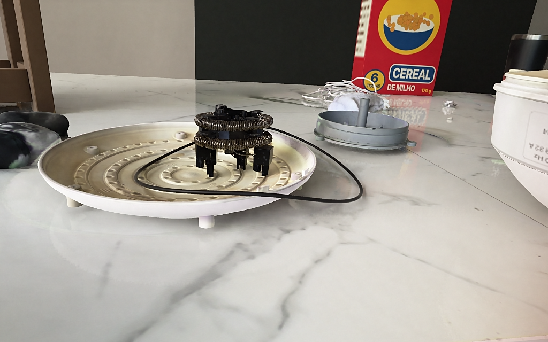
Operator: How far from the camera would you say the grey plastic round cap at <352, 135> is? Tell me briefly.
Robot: That's 37.2 cm.
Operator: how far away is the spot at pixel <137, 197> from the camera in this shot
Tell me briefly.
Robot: About 22.3 cm.
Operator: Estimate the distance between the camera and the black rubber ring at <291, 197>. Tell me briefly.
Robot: Close to 20.0 cm.
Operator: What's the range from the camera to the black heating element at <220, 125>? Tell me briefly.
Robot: Around 23.6 cm.
